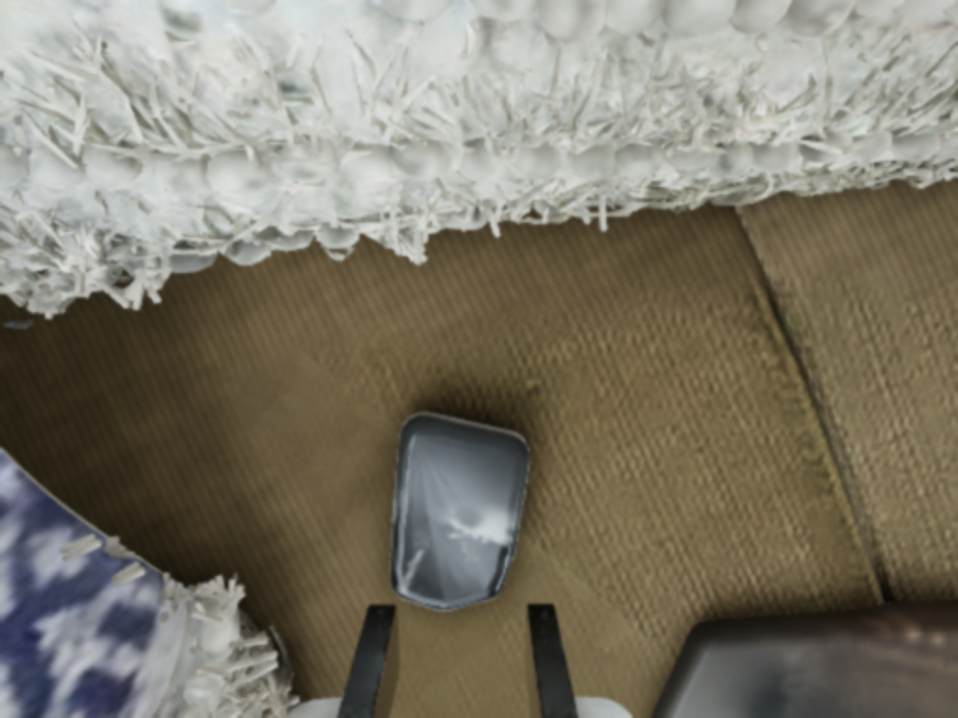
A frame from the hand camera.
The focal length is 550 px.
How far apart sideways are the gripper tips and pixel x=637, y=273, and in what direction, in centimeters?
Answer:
6.6 cm right.
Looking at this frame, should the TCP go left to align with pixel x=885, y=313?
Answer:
No.
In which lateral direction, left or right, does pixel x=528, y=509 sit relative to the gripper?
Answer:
Right.
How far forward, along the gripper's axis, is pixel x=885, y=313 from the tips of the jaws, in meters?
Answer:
0.091 m.
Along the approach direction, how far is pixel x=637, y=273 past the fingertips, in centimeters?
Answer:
9.5 cm.
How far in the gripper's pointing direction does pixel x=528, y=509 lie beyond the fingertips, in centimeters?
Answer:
7.2 cm.
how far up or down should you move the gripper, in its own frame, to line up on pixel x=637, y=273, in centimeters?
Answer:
8.4 cm up.
